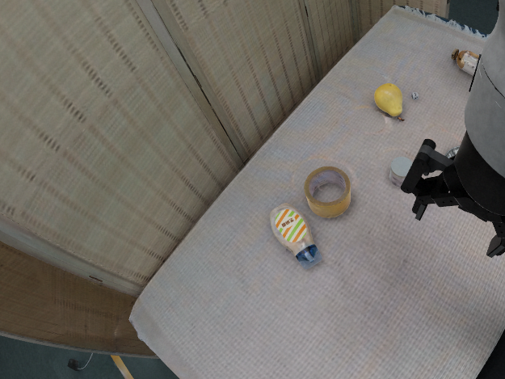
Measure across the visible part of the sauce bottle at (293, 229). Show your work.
Real size ≈ 6.9 cm
Edge pixels: (278, 239), (307, 221)
Size in pixels = √((307 - 278)² + (239 - 221)²) = 34 px
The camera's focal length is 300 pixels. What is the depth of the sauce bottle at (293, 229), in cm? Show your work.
Depth = focal length · real size / size in pixels = 300 · 6.9 / 34 = 60.9 cm
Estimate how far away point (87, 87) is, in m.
0.412
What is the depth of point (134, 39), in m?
0.445
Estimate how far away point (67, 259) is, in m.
0.490
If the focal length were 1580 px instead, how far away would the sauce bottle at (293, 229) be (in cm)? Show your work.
Depth = focal length · real size / size in pixels = 1580 · 6.9 / 34 = 320.6 cm
